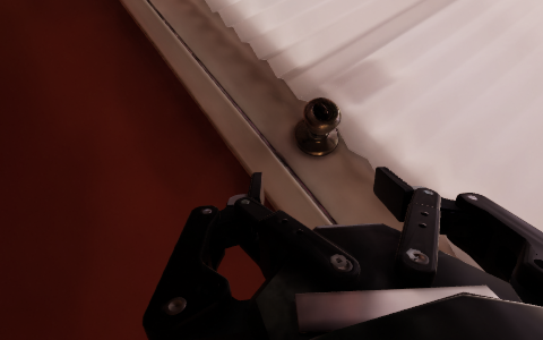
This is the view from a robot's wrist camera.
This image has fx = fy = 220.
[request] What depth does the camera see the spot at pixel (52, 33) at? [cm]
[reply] The spot at pixel (52, 33) sits about 42.5 cm away.
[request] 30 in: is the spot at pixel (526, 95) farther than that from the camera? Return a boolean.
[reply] False
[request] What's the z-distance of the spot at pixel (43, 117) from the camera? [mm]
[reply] I'd say 348 mm.
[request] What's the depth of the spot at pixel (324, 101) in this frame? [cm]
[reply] About 26.7 cm.
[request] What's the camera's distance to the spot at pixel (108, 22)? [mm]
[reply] Estimated at 433 mm.
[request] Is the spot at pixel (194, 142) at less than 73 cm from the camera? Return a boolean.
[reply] True
